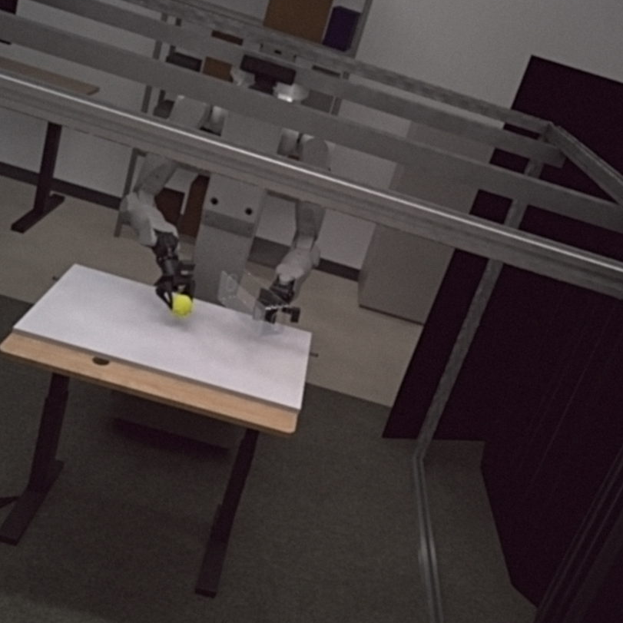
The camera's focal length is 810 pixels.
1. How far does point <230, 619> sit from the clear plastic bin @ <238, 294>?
~3.1 feet
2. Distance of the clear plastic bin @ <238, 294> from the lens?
~7.6 feet
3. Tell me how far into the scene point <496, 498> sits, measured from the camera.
~10.7 feet
